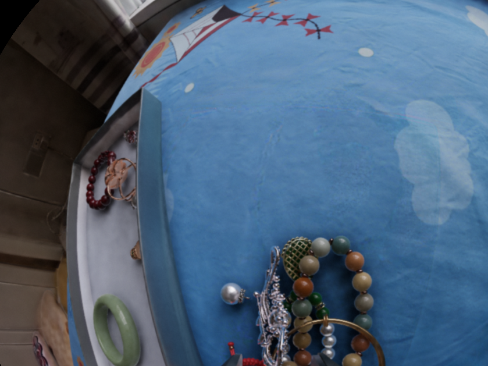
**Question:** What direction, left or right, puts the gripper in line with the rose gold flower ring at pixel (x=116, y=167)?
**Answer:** I'm going with left.

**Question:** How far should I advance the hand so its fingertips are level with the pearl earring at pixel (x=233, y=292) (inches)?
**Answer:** 2.3 in along the approach axis.

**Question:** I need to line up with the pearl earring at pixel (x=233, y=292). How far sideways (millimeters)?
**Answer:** Looks like 24 mm left.

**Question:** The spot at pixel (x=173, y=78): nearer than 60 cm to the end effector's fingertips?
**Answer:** Yep

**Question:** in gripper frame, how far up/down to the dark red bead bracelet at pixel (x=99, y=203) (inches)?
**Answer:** Shift 2.7 in up.

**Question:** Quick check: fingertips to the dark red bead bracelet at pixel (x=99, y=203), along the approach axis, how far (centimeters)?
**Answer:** 12.7 cm forward.

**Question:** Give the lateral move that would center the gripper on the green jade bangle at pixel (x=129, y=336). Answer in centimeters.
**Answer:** Should be 12.5 cm left.

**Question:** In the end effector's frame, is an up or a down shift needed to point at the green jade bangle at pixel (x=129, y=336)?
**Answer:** The gripper should go down.

